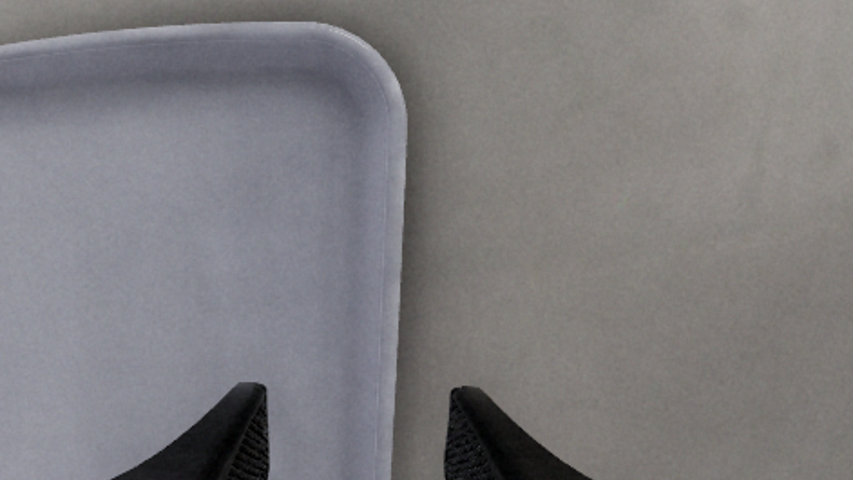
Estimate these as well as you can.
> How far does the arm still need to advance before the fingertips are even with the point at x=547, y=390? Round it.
4 cm
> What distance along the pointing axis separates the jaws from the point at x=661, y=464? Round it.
4 cm
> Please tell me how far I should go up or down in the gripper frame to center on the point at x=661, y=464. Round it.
down: 6 cm
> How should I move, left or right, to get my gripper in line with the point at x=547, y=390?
right
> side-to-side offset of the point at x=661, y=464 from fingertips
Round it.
right: 11 cm
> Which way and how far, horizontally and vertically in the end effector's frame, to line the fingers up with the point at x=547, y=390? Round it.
right: 6 cm, down: 2 cm
